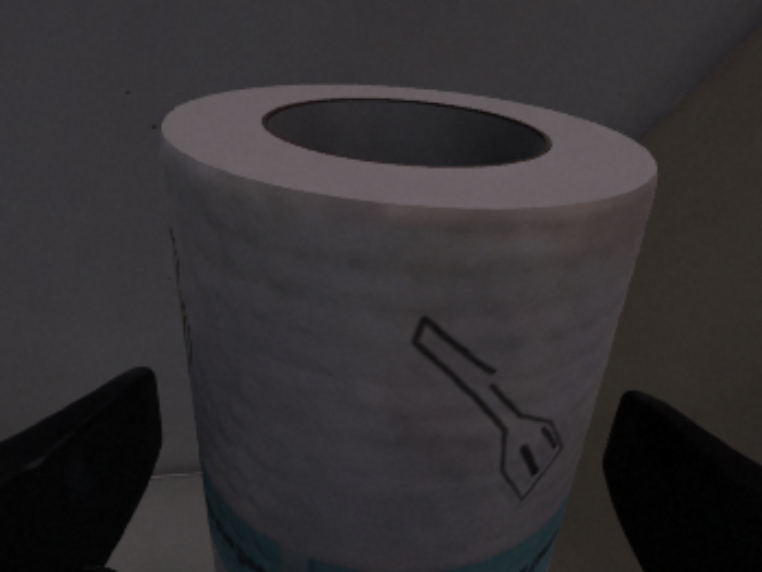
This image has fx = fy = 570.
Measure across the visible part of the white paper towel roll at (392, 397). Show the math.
True span ≈ 6.4 cm
Edge pixels: (190, 388), (593, 406)
Span in the image = √((593 − 190)² + (406 − 388)²) = 403 px
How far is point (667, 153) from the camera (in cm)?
48.1
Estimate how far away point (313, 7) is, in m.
0.33
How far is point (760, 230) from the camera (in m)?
0.41
